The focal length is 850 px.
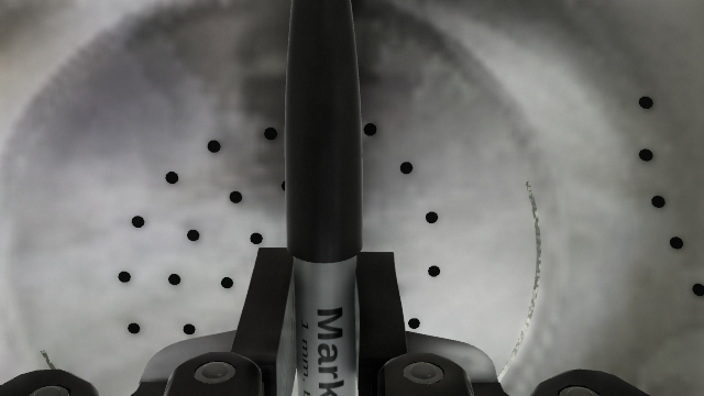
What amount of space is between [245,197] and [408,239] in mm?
35

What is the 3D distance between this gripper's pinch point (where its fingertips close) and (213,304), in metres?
0.038

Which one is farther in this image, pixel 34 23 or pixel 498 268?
pixel 498 268

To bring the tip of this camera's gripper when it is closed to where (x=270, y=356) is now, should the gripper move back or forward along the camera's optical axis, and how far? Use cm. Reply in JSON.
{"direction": "back", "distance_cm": 3.8}

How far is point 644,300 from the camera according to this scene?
17.7 centimetres

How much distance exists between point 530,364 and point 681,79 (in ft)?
0.238

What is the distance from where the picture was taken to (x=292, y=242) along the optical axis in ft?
0.456

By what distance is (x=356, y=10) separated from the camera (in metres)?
0.161

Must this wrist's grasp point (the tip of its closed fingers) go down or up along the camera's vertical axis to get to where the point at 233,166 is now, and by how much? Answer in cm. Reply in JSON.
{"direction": "up", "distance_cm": 2.6}

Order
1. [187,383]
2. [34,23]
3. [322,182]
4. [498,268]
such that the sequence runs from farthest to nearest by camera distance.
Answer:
[498,268]
[34,23]
[322,182]
[187,383]

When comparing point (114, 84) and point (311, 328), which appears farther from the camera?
point (114, 84)

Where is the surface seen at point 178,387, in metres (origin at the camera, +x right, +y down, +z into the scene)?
(-0.022, 0.024, 0.105)

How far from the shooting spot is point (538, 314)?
18.5cm

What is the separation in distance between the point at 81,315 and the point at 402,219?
7.2 cm

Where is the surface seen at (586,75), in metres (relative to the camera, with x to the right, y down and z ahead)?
(0.045, -0.023, 0.161)

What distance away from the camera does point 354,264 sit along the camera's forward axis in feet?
0.469

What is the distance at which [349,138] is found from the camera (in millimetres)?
131

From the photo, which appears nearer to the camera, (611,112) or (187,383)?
(187,383)

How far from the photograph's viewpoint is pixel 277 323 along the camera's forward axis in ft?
0.410

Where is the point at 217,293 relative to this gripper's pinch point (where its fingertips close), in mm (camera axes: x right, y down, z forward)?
(-24, 1, 27)

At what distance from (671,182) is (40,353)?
137mm

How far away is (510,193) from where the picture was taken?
0.575 ft

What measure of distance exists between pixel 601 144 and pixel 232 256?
0.079 m

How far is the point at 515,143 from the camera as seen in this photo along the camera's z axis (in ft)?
0.563

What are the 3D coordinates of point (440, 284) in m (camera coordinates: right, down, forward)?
(0.019, 0.019, 0.182)

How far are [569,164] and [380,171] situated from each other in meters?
0.038

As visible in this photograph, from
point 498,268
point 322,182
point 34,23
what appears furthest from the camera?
point 498,268
